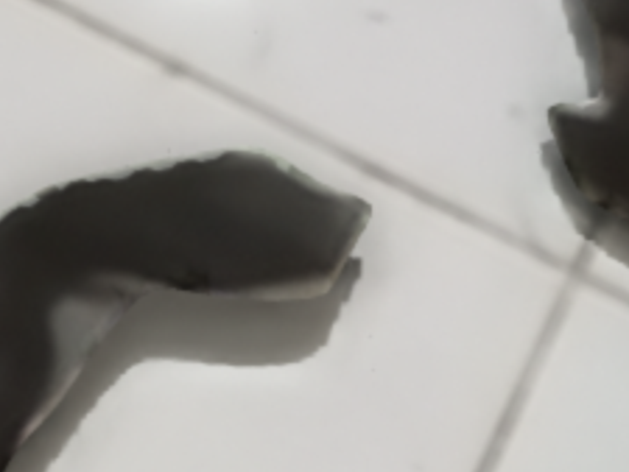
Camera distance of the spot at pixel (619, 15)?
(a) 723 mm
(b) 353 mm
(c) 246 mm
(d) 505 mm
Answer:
d
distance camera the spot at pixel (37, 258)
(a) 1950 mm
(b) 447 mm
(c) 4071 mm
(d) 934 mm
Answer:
b
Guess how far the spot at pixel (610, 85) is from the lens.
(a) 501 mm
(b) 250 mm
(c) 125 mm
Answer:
a
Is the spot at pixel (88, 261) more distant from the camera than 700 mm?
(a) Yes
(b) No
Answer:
b
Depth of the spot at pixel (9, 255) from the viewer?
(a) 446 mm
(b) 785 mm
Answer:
a
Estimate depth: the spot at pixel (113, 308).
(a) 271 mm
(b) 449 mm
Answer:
b
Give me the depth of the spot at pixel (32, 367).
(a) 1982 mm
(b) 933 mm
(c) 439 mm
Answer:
c
